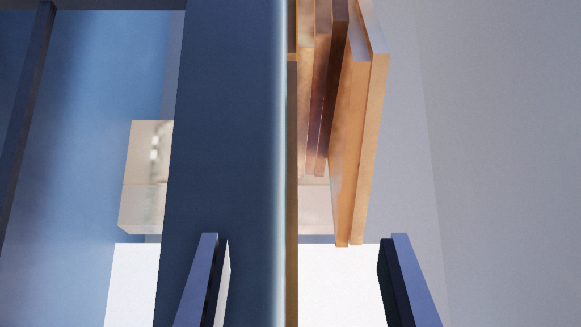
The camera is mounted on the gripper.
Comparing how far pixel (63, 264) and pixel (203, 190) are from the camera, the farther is pixel (63, 264).
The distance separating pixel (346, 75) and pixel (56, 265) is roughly 152.0 cm.
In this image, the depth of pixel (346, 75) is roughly 31.2 cm.
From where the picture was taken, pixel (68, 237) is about 162.6 cm away.
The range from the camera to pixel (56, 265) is 154.4 cm.
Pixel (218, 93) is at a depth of 17.9 cm.
